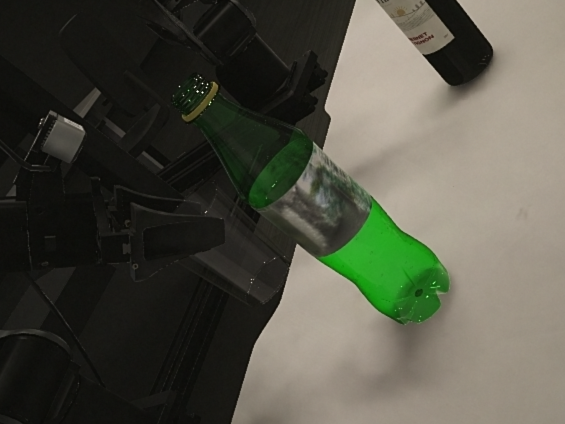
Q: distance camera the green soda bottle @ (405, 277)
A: about 44.8 cm
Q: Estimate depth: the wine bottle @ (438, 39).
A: about 61.7 cm
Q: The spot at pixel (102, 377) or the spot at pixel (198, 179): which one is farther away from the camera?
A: the spot at pixel (198, 179)
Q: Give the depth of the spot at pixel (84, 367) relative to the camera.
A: about 100.6 cm
